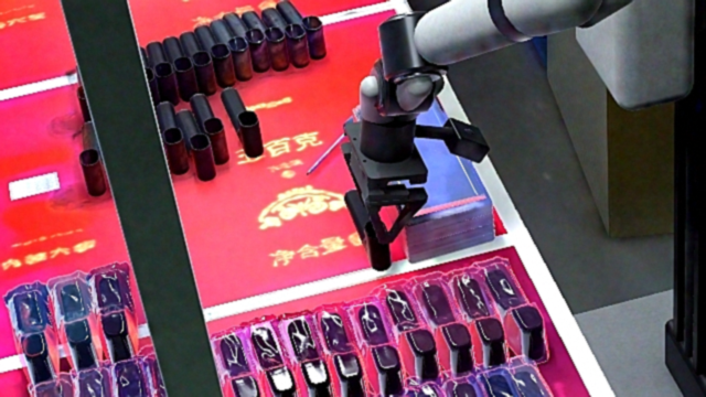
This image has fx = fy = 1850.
depth from camera for the point at 410,68
Measure in centimetres. Roughly is fine. Reply in plain English.
The point at 410,68 has a depth from the camera of 178 cm.
Would the point at 397,128 be more than 400 cm from the camera in this shot? Write 1 for yes and 0 for no.
0
From where the camera stands, is the point at 581,79 or the point at 447,58 closer? Reply in plain English.
Between the point at 581,79 and the point at 447,58, the one more in the foreground is the point at 447,58.
please estimate depth for the point at 653,14
Measure in centimetres. Roughly is fine. Reply in plain English.
In camera coordinates, the point at 653,14 has a depth of 202 cm.
Estimate how far from the lens the point at 695,393 is. Measure in centimetres. Roughly is fine. Reply in plain English.
The image puts the point at 695,393 at a depth of 248 cm.
